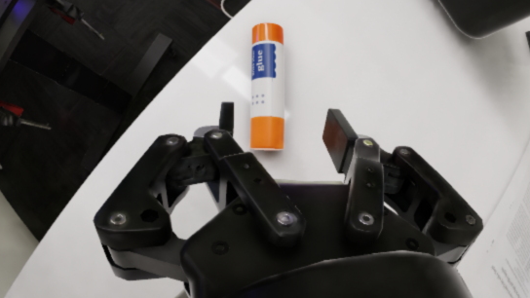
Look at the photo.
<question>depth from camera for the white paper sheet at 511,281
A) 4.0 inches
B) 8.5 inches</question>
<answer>B</answer>
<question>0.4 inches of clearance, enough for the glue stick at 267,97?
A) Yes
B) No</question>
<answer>B</answer>
